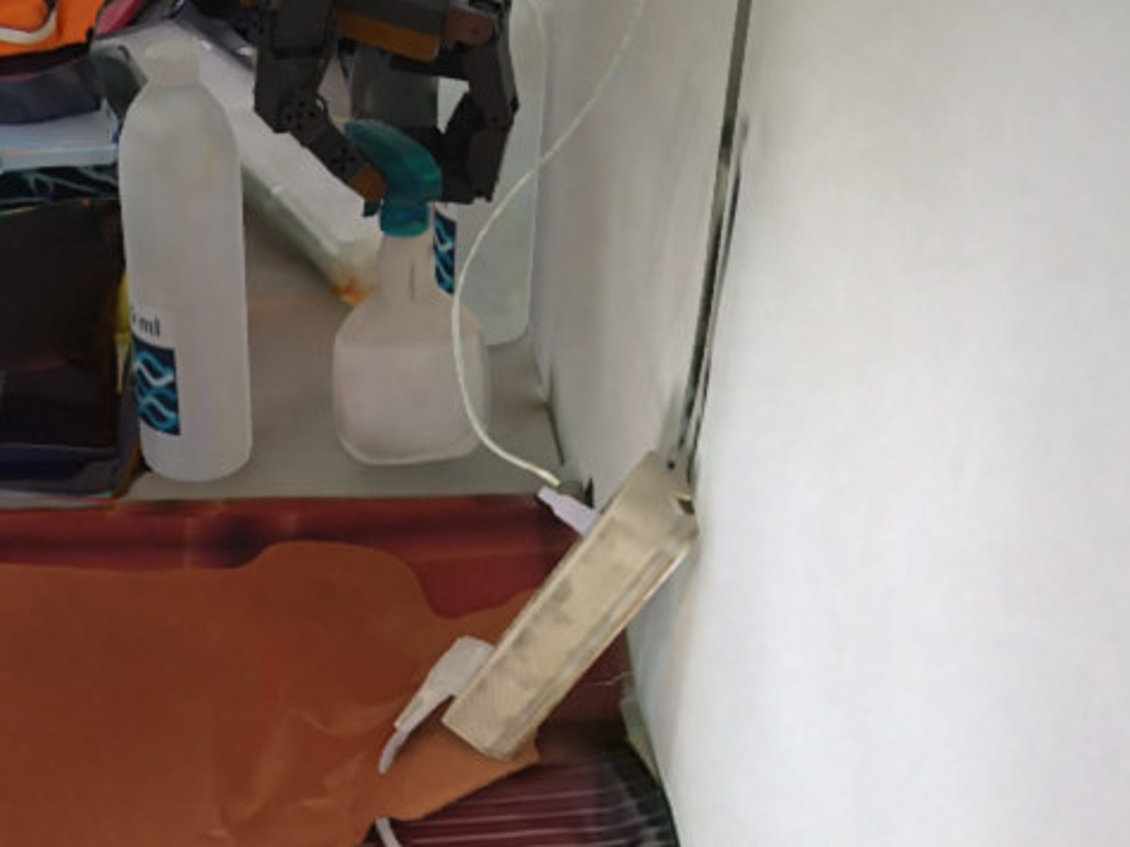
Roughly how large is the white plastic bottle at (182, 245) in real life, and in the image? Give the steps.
Real span ≈ 26.3 cm
Edges: (175, 86), (194, 480)
Span in the image = √((194 - 175)² + (480 - 86)²) = 394 px
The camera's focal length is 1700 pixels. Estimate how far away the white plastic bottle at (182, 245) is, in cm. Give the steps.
Depth = focal length × real span / span in the image = 1700 × 26.3 / 394 = 113.5 cm
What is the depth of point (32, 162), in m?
1.28
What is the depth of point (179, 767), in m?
0.91
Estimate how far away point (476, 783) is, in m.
0.90
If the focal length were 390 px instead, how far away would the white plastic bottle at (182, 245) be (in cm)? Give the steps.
Depth = focal length × real span / span in the image = 390 × 26.3 / 394 = 26.0 cm
